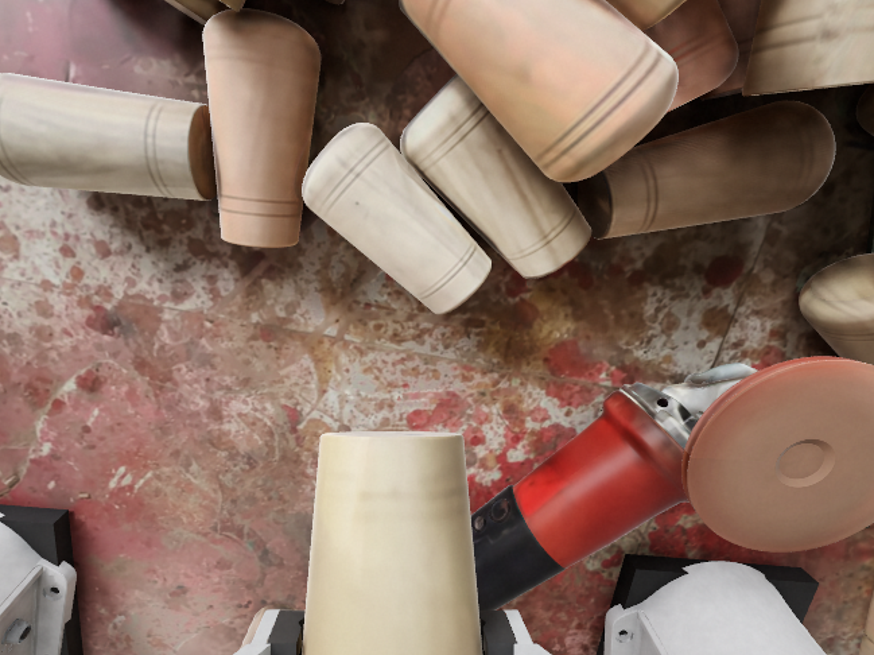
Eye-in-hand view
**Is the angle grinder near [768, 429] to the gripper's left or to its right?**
Compared with the jaws, the angle grinder near [768, 429] is off to the right.

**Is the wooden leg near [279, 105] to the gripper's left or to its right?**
Compared with the jaws, the wooden leg near [279, 105] is off to the left.

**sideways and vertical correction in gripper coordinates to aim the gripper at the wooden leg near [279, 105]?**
Aligning the claw with the wooden leg near [279, 105] in the tool frame takes 2.5 inches left and 9.2 inches up.

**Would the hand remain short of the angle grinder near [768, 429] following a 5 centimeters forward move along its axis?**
yes

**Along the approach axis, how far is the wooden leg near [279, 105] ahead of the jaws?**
Along the gripper's pointing direction, the wooden leg near [279, 105] lies ahead of the fingertips by 2.6 inches.

